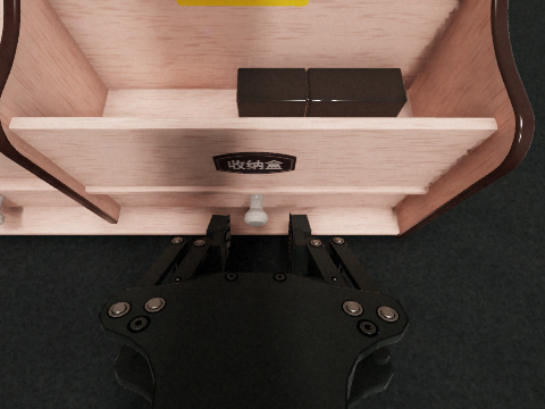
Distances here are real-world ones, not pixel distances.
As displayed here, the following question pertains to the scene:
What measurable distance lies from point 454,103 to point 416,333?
11.5 cm

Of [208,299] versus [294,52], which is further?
[294,52]

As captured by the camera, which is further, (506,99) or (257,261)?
(257,261)

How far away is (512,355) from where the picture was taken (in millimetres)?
159

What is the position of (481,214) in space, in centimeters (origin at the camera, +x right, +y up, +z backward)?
(12.7, -0.6, -18.8)

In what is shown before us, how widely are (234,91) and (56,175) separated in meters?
0.09

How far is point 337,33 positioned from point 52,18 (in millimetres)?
114

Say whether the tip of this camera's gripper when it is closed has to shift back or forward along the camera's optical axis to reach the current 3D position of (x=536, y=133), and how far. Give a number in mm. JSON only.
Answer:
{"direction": "forward", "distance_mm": 51}

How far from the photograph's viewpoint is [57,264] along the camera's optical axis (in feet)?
0.56

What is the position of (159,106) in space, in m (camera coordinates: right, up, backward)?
(-0.058, 0.050, -0.155)

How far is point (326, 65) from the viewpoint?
5.74 inches

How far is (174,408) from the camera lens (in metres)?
0.07

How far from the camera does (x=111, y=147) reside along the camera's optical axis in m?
0.11

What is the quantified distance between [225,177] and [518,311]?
17.2cm

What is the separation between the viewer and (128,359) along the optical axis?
0.318 ft

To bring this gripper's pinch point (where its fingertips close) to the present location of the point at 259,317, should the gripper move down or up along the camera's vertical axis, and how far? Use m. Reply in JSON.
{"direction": "down", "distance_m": 0.022}

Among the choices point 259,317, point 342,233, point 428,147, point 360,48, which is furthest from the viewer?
point 342,233

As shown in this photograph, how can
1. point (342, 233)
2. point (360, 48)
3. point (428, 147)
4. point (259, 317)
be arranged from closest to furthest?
1. point (259, 317)
2. point (428, 147)
3. point (360, 48)
4. point (342, 233)

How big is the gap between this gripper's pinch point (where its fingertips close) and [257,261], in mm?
26

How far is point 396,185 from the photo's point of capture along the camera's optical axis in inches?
5.53

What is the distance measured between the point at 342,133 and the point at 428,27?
0.07 meters

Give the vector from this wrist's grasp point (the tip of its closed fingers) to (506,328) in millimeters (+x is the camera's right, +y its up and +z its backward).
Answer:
(131, -55, -5)

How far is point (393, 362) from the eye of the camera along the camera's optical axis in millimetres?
157

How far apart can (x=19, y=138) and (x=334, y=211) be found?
0.474ft

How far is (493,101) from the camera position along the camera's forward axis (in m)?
0.10

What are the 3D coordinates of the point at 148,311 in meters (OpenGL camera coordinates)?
(-0.036, -0.031, -0.088)

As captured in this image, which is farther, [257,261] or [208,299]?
[257,261]
